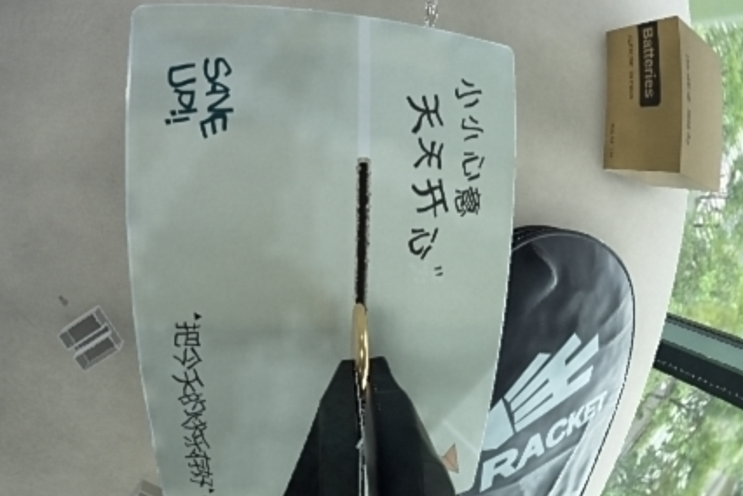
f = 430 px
Relative to the jaws, the side-to-side position of the brown cardboard box seen at x=665, y=105 is 265 millimeters to the right.
Only counting the approach direction, the brown cardboard box seen at x=665, y=105 is forward of the fingertip plane by 203 millimeters.
